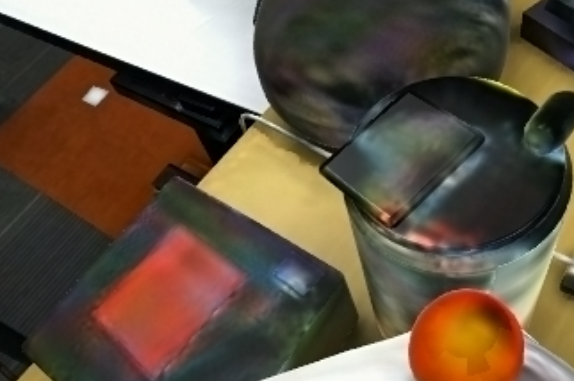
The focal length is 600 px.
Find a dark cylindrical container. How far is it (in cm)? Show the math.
Location: (419, 191)
Edges: (344, 195), (561, 227)
Apparent size = sqrt((561 - 344)^2 + (227 - 195)^2) = 219 px
Physical size ≈ 7.2 cm
Distance from the camera = focal length * physical size / apparent size = 600 * 7.2 / 219 = 19.7 cm
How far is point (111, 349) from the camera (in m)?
0.284
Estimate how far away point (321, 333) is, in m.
0.286
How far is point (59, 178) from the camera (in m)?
1.485
